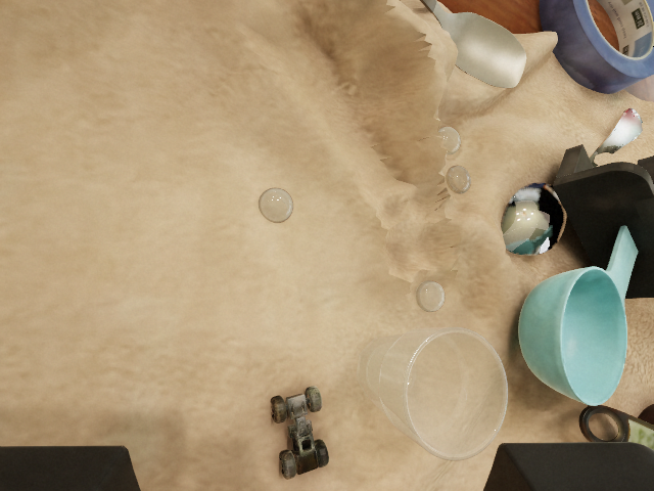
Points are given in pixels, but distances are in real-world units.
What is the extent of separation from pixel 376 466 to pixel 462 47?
0.829 ft

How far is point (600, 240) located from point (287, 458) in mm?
227

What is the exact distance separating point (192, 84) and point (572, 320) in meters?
0.250

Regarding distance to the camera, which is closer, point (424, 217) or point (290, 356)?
point (290, 356)

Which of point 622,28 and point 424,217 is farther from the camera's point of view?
point 622,28

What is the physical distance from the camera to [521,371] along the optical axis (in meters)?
0.237

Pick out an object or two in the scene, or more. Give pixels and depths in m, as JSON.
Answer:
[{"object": "glass pebble", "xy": [281, 207], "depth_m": 0.192}, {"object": "small toy buggy", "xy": [291, 463], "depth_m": 0.176}, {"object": "clear cup", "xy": [441, 385], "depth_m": 0.194}]

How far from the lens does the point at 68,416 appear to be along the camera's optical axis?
0.516 ft

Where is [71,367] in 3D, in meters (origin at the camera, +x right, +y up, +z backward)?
(-0.106, -0.050, -0.160)

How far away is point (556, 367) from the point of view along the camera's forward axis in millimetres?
185

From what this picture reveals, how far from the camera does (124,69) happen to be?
0.174 metres

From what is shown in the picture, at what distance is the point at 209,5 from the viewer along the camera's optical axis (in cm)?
17.9

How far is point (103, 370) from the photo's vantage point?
6.43 inches

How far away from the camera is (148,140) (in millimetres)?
180

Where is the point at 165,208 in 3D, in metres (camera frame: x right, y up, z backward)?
(-0.075, 0.017, -0.180)

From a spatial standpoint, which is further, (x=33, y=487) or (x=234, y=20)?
(x=234, y=20)

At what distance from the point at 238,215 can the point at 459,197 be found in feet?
0.444

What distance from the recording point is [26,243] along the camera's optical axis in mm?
159
